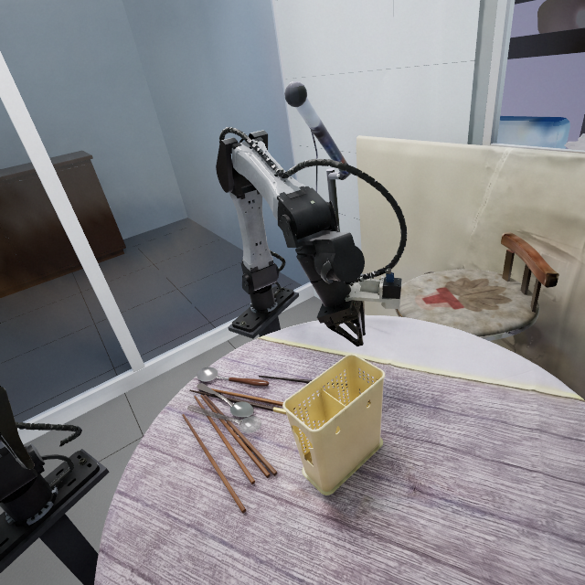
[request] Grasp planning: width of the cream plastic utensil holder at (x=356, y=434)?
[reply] roughly 17.8 centimeters
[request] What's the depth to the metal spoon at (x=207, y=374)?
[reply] Approximately 85.5 centimeters.
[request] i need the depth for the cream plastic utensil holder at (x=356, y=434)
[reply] That's 57.3 centimeters.
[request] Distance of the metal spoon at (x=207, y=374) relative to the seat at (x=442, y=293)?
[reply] 74.9 centimeters or so.
